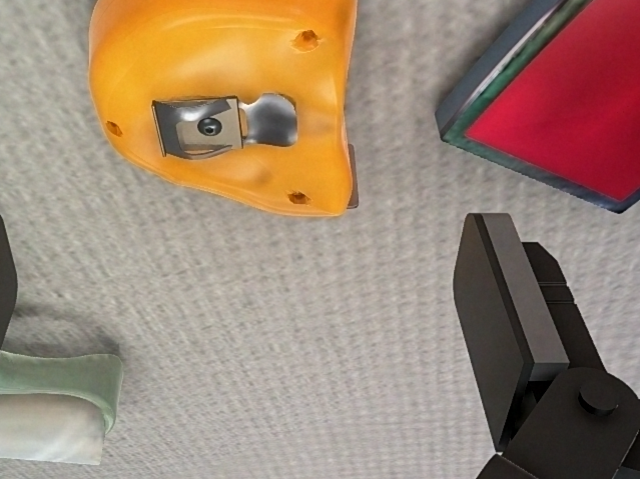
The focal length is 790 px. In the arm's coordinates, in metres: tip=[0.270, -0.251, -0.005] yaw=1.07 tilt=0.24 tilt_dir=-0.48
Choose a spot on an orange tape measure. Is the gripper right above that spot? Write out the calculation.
Orange tape measure: pixel (250, 96)
Going straight down, the gripper lands at: (237, 80)
Error right in the image ≈ 0.003 m
Error up in the image ≈ -0.004 m
Image right, in the arm's axes = (cos(yaw), sin(yaw)) = (cos(1.07), sin(1.07)) = (0.480, 0.877)
Image up, in the arm's axes = (-sin(yaw), cos(yaw)) = (-0.877, 0.480)
Move = error right * image right + error up * image up = 0.003 * (0.480, 0.877) + (-0.004) * (-0.877, 0.480) = (0.005, 0.001) m
New position = tip + move = (0.270, -0.251) + (0.005, 0.001) = (0.275, -0.250) m
Length of the move = sqrt(0.005^2 + 0.001^2) = 0.005 m
Lined up (within 0.02 m)? 0.005 < 0.02, so yes
